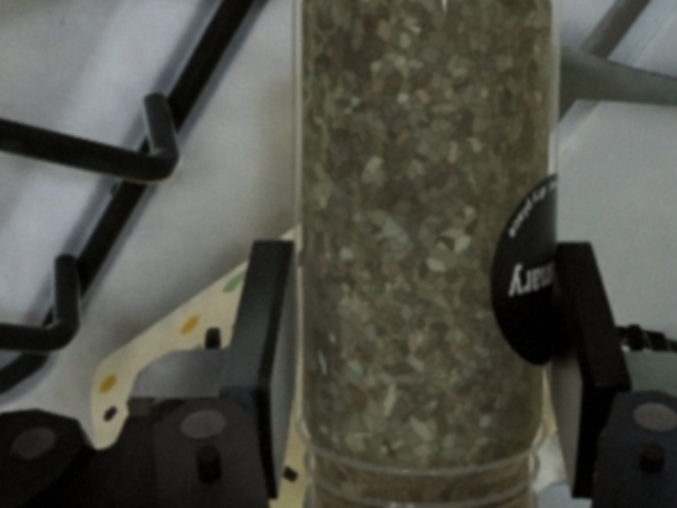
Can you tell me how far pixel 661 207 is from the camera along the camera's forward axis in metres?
0.34

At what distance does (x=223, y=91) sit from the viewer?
258 millimetres

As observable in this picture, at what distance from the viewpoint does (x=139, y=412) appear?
5.69 inches

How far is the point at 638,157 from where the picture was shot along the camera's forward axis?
316mm

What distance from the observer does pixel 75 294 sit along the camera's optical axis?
27.6cm

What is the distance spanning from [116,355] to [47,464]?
0.17 meters

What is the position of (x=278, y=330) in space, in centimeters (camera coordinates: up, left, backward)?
(-1.0, 0.8, -14.4)

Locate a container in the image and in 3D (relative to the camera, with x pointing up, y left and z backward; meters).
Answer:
(392, 319), at (-0.009, -0.008, -0.147)

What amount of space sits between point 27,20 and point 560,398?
6.64 inches

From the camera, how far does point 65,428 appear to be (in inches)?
4.96

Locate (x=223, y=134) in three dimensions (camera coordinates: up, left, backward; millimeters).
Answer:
(31, 30, -268)

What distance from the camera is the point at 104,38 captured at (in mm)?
262

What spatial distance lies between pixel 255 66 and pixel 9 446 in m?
0.15

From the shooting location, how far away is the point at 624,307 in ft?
1.23
